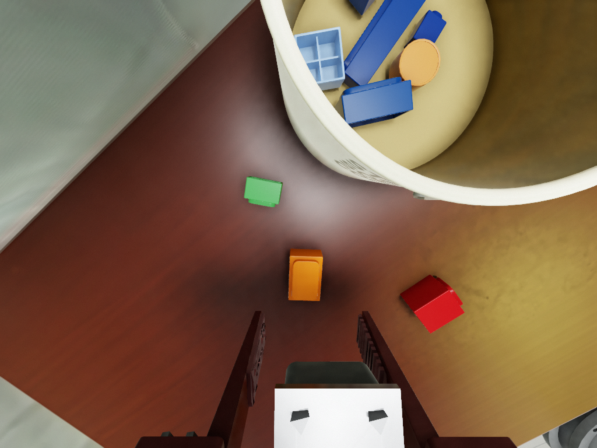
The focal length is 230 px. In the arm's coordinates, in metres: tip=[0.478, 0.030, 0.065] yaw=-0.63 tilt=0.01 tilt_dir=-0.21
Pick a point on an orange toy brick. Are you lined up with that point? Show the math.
Orange toy brick: at (304, 278)
Going straight down, the gripper lands at: (306, 275)
Error right in the picture ≈ -0.003 m
Error up in the picture ≈ -0.003 m
Picture right, in the arm's axes = (cos(yaw), sin(yaw)) = (cos(-0.63), sin(-0.63)) = (0.808, -0.589)
Picture up, in the arm's axes = (-sin(yaw), cos(yaw)) = (0.589, 0.808)
Move = error right * picture right + error up * picture up = -0.003 * (0.808, -0.589) + (-0.003) * (0.589, 0.808) = (-0.004, -0.001) m
Target = tip + move = (0.478, 0.030) + (-0.004, -0.001) = (0.474, 0.029) m
Distance to move = sqrt((-0.004)^2 + (-0.001)^2) = 0.004 m
Lined up (within 0.02 m)? 0.004 < 0.02, so yes
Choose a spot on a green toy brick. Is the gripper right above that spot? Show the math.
Green toy brick: at (266, 192)
Going straight down, the gripper lands at: (306, 275)
Error right in the picture ≈ -0.037 m
Error up in the picture ≈ 0.077 m
Picture right, in the arm's axes = (cos(yaw), sin(yaw)) = (cos(-0.63), sin(-0.63)) = (0.808, -0.589)
Picture up, in the arm's axes = (-sin(yaw), cos(yaw)) = (0.589, 0.808)
Move = error right * picture right + error up * picture up = -0.037 * (0.808, -0.589) + 0.077 * (0.589, 0.808) = (0.015, 0.084) m
Target = tip + move = (0.478, 0.030) + (0.015, 0.084) = (0.493, 0.114) m
Distance to move = sqrt(0.015^2 + 0.084^2) = 0.085 m
Lined up (within 0.02 m)? 0.085 >= 0.02, so no
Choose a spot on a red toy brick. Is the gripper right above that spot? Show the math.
Red toy brick: at (443, 301)
Going straight down, the gripper lands at: (306, 275)
Error right in the picture ≈ 0.128 m
Error up in the picture ≈ -0.023 m
Picture right, in the arm's axes = (cos(yaw), sin(yaw)) = (cos(-0.63), sin(-0.63)) = (0.808, -0.589)
Picture up, in the arm's axes = (-sin(yaw), cos(yaw)) = (0.589, 0.808)
Move = error right * picture right + error up * picture up = 0.128 * (0.808, -0.589) + (-0.023) * (0.589, 0.808) = (0.090, -0.094) m
Target = tip + move = (0.478, 0.030) + (0.090, -0.094) = (0.568, -0.064) m
Distance to move = sqrt(0.090^2 + (-0.094)^2) = 0.130 m
Lined up (within 0.02 m)? 0.130 >= 0.02, so no
